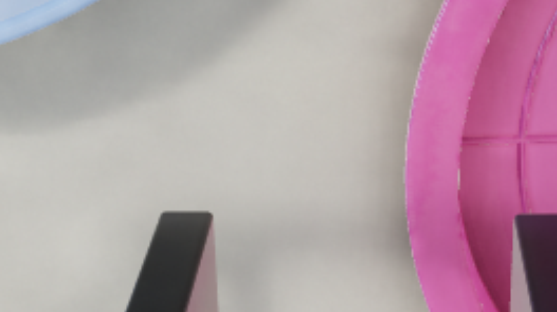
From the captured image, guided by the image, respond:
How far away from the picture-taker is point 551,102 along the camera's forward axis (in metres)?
0.260

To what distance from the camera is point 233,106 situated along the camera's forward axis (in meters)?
0.266

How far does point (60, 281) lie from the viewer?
284 mm

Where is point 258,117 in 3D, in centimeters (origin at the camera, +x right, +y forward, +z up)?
(-0.4, 26.7, 0.8)

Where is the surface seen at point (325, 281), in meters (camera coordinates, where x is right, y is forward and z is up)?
(0.010, 0.282, -0.026)

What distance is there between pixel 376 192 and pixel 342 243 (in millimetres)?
13

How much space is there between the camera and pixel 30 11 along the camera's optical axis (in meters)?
0.182

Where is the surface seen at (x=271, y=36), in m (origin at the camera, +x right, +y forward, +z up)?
(-0.001, 0.260, 0.023)

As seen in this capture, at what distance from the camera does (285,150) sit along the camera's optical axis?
270 millimetres

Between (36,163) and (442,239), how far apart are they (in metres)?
0.081

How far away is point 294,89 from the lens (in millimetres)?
264

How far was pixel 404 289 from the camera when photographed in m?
0.282

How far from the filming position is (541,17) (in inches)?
9.95

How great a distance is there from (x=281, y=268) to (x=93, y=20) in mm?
64

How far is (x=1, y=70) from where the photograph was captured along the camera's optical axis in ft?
0.869
